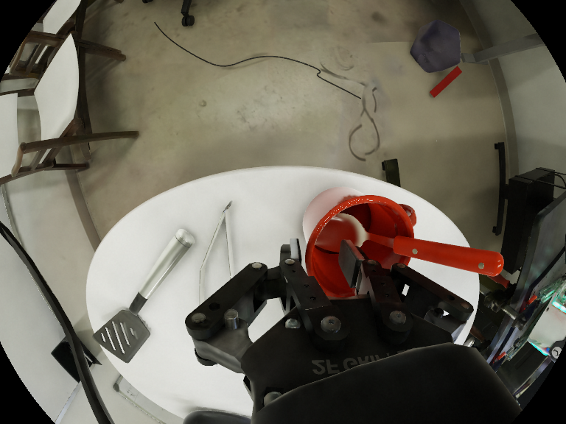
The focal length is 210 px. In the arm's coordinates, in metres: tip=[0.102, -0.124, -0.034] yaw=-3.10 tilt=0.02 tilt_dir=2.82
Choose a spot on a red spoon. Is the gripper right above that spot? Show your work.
Red spoon: at (340, 225)
Spot straight below the gripper: (308, 224)
Gap right in the picture ≈ 0.031 m
Gap up in the picture ≈ 0.004 m
Picture right, in the arm's axes = (cos(yaw), sin(yaw)) = (cos(-3.10), sin(-3.10)) = (-0.999, -0.042)
Picture up, in the arm's axes = (-sin(yaw), cos(yaw)) = (0.042, -0.999)
Move = gap right × picture right + gap up × picture up = 0.031 × (-0.999, -0.042) + 0.004 × (0.042, -0.999) = (-0.031, -0.005) m
New position = tip + move = (0.102, -0.124) + (-0.031, -0.005) = (0.071, -0.129) m
Length of the move = √((-0.031)² + (-0.005)²) = 0.031 m
Lined up (within 0.02 m)? 0.031 ≥ 0.02, so no
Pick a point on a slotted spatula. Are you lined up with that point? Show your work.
Slotted spatula: at (133, 319)
Spot straight below the gripper: (308, 224)
Gap right in the picture ≈ -0.266 m
Gap up in the picture ≈ -0.177 m
Picture right, in the arm's axes = (cos(yaw), sin(yaw)) = (cos(-3.10), sin(-3.10)) = (-0.999, -0.042)
Picture up, in the arm's axes = (-sin(yaw), cos(yaw)) = (0.042, -0.999)
Move = gap right × picture right + gap up × picture up = -0.266 × (-0.999, -0.042) + (-0.177) × (0.042, -0.999) = (0.258, 0.188) m
New position = tip + move = (0.102, -0.124) + (0.258, 0.188) = (0.360, 0.064) m
Length of the move = √(0.258² + 0.188²) = 0.319 m
Lined up (within 0.02 m)? 0.319 ≥ 0.02, so no
